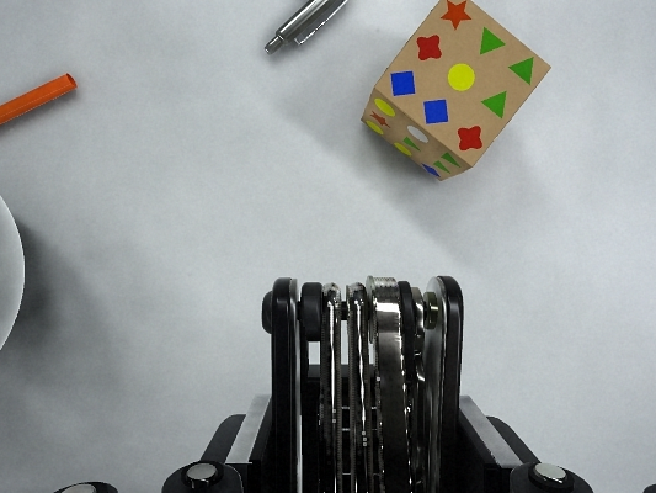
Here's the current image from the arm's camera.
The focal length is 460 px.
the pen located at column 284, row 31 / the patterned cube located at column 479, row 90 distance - 104 mm.
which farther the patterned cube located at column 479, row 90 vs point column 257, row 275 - Point column 257, row 275.
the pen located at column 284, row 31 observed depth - 232 mm.
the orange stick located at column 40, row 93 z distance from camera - 234 mm.
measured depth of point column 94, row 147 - 243 mm.
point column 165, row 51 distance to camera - 241 mm.
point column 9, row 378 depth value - 246 mm.
